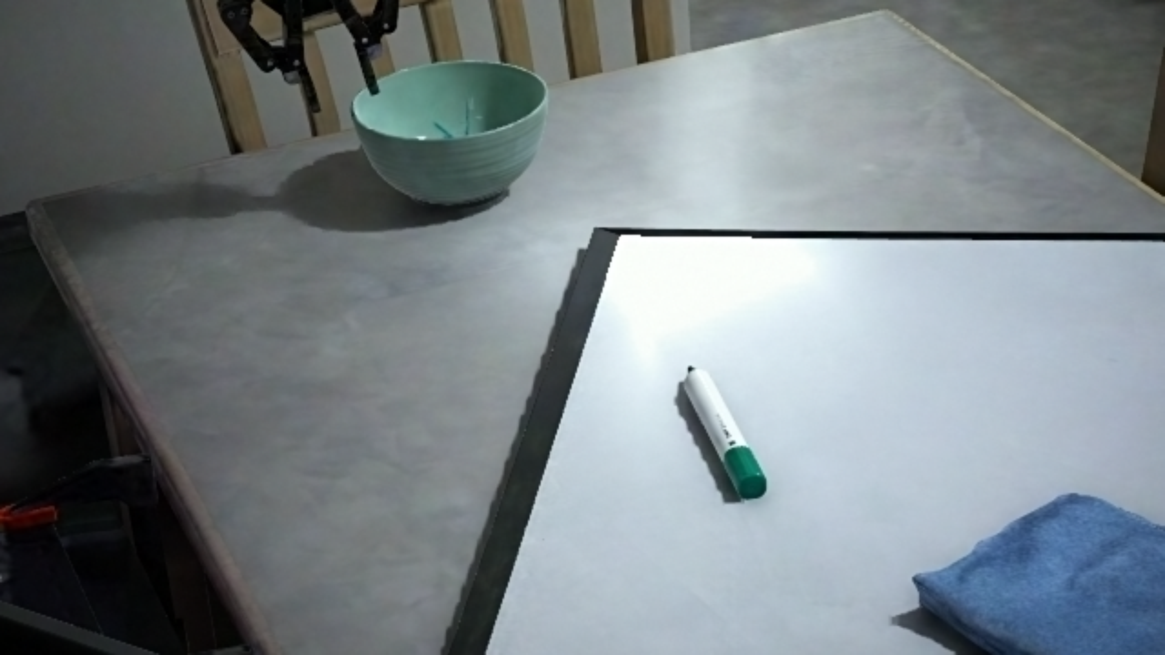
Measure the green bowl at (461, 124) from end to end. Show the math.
True span: about 13.8 cm
Edge pixels: (356, 134), (541, 134)
Span in pixels = 541 - 356 = 185 px
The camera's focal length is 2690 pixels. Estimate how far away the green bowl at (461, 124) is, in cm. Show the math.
Distance from the camera = focal length * true span / span in pixels = 2690 * 13.8 / 185 = 200.7 cm
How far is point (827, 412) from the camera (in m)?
1.702
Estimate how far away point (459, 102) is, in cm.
210.3
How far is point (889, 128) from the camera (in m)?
2.108
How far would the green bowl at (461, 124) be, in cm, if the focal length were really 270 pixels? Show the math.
Distance from the camera = focal length * true span / span in pixels = 270 * 13.8 / 185 = 20.1 cm
